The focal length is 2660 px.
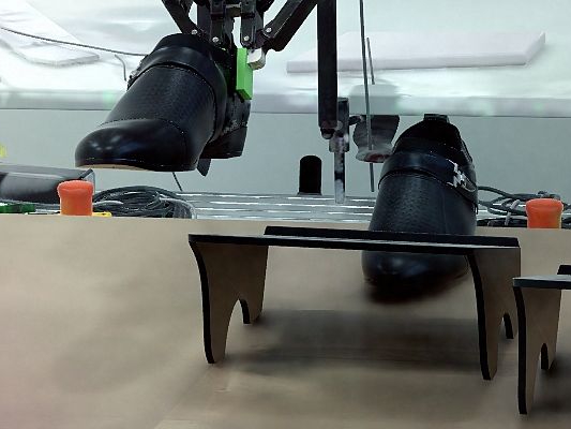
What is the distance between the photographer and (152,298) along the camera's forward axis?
7.295 ft

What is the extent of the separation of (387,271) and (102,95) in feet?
3.233

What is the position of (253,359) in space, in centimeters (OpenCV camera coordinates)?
(-2.5, 11.2, 205.8)

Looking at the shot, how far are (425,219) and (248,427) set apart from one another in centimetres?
41.0

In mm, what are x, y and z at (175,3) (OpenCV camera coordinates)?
(-90, -171, 2163)

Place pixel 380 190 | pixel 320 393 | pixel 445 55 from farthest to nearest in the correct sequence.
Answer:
pixel 445 55
pixel 380 190
pixel 320 393

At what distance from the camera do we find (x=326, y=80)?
2832 millimetres

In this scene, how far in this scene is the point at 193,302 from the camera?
7.248ft

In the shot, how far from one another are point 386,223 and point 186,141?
0.282m

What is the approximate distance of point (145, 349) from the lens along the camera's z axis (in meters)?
2.089

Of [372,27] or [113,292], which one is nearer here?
[113,292]

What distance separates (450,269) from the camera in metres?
2.227

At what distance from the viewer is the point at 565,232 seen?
2405 millimetres

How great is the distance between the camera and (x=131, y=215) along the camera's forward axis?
284.5 centimetres

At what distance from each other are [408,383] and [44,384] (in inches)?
10.82

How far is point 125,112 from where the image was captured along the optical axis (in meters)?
2.045

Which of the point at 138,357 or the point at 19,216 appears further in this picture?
the point at 19,216
